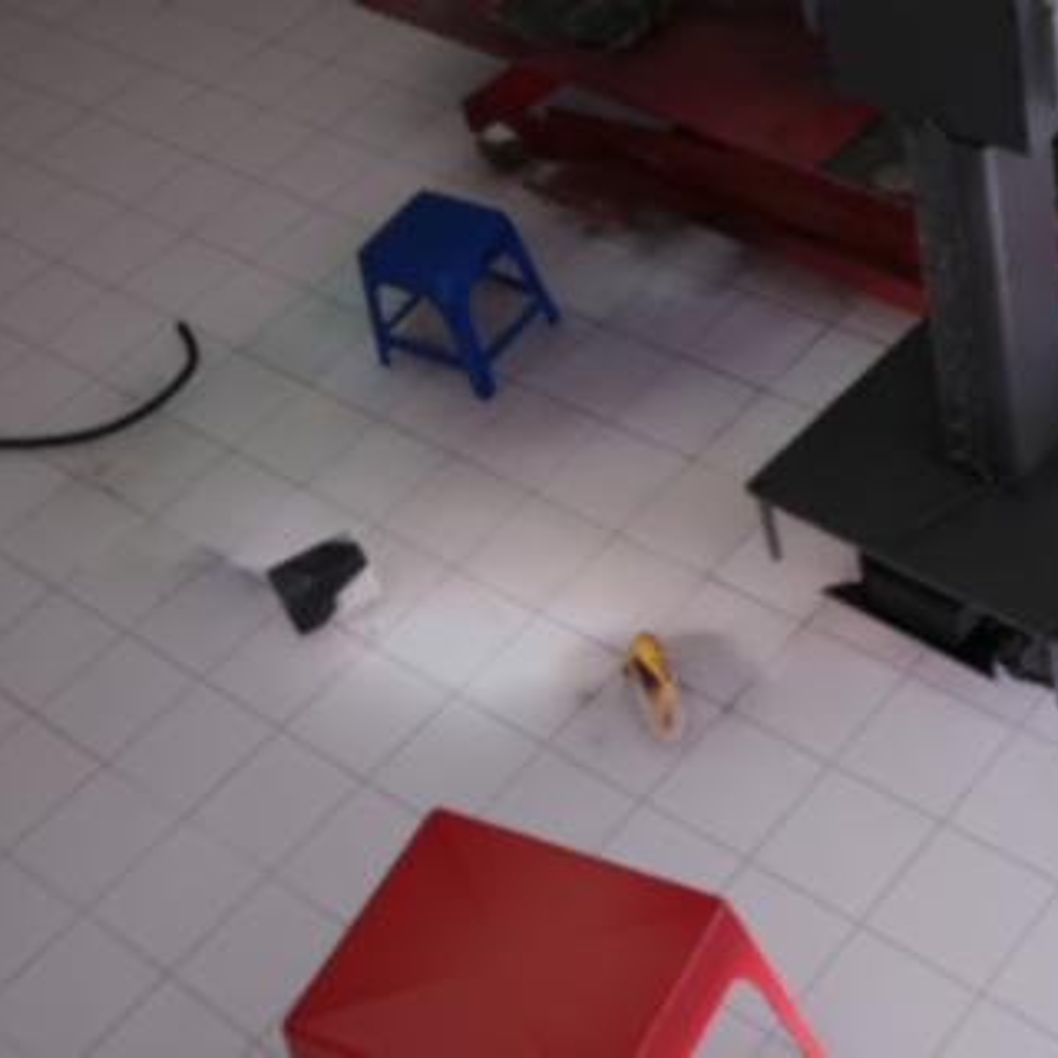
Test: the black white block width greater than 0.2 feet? yep
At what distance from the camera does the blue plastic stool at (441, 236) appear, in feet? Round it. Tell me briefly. Roughly 12 feet from the viewpoint.
